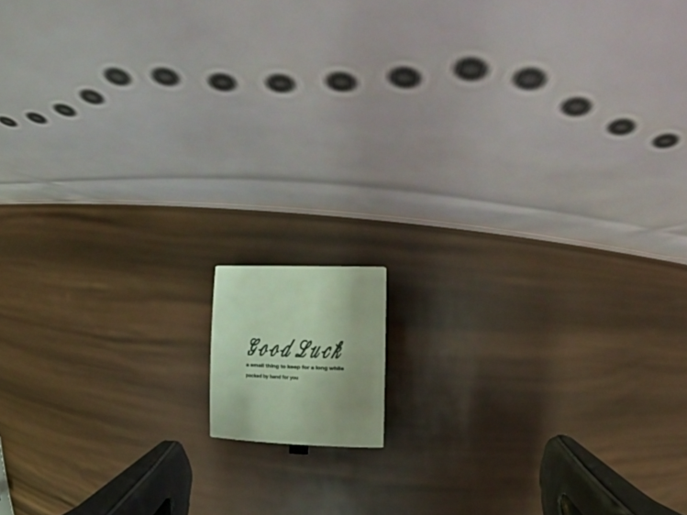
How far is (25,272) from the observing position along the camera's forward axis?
23.3 cm

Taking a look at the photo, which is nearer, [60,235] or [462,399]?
[462,399]

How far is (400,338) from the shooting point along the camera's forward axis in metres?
0.206

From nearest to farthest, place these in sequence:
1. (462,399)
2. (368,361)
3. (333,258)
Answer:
1. (368,361)
2. (462,399)
3. (333,258)

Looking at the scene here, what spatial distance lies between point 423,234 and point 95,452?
233 millimetres

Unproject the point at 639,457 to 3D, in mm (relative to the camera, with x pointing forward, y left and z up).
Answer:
(178, -172, -114)

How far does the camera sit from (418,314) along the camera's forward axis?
207 mm

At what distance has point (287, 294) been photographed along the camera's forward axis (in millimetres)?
179

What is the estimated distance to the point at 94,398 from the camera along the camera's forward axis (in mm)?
210

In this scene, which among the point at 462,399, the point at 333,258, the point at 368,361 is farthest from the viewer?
the point at 333,258

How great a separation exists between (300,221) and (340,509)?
15.5cm

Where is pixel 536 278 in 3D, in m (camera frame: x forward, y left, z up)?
(0.207, -0.103, -0.010)

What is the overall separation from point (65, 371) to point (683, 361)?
38.4 centimetres

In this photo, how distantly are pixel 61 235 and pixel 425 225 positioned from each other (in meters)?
0.233

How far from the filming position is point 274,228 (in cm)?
22.4

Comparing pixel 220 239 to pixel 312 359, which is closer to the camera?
pixel 312 359

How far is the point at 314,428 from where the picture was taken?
6.52 inches

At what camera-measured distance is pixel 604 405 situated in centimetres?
18.8

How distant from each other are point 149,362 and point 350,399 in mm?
121

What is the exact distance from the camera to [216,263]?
222 mm

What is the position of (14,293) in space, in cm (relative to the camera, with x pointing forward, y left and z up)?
(23.1, 23.4, -2.0)

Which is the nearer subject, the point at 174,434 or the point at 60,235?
the point at 174,434

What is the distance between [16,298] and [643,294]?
0.408 metres
